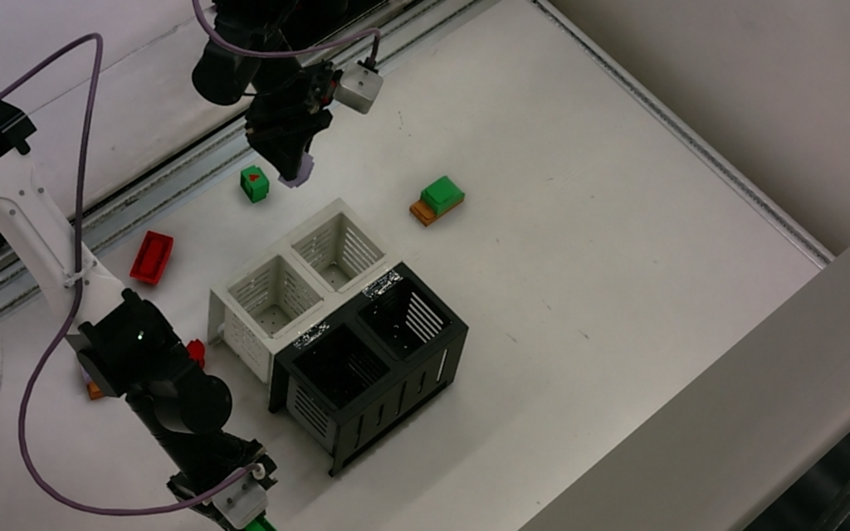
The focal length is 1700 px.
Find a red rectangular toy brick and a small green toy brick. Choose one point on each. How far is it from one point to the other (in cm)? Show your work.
Red rectangular toy brick: at (144, 270), depth ≈ 197.2 cm
Small green toy brick: at (258, 188), depth ≈ 203.9 cm
Gap across the image ≈ 15.9 cm
Depth gap = 203.9 - 197.2 = 6.7 cm
Distance = √(gap across the image² + depth gap²) = √(15.9² + 6.7²) = 17.3 cm
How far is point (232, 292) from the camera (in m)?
1.859
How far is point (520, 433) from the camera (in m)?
1.946
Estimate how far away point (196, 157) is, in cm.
211.8
